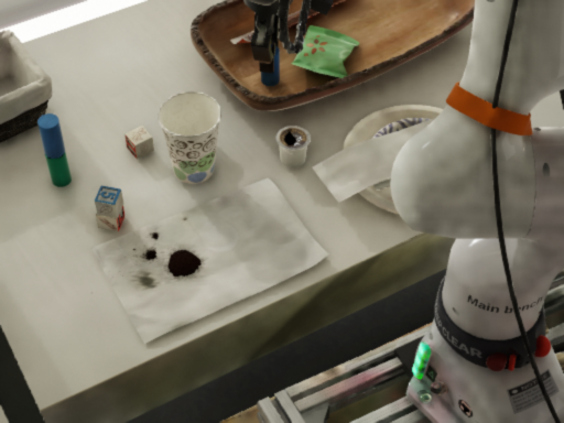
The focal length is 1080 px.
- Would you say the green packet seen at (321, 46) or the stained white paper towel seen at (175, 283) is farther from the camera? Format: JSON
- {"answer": "green packet"}
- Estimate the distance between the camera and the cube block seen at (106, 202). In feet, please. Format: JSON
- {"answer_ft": 4.8}
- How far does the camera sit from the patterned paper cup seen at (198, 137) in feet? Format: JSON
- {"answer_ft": 4.8}
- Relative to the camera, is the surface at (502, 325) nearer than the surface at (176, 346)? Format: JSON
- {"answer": true}
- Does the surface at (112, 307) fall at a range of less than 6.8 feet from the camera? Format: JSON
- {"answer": true}
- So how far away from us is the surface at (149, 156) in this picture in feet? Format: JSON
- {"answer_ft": 5.3}
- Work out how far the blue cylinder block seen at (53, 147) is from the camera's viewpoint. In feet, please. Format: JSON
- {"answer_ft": 4.9}
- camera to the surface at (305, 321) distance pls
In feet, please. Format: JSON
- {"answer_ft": 5.0}
